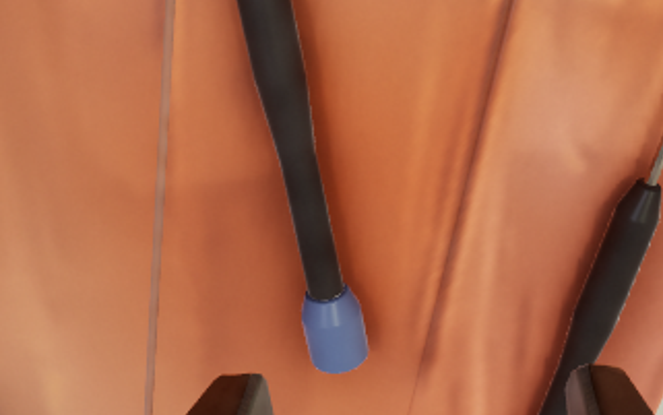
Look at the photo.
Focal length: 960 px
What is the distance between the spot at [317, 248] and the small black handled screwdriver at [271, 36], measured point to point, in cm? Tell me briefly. Close to 4.4 centimeters.
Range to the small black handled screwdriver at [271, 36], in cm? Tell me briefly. Maybe 16.8 centimeters.
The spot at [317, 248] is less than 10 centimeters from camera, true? No.
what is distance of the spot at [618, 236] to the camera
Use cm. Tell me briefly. Looks like 18.6 centimeters.
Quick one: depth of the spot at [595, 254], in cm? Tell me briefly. Depth: 19.4 centimeters.
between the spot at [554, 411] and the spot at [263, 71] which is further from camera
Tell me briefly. That would be the spot at [554, 411].
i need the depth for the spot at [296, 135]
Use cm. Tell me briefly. Close to 17.8 centimeters.
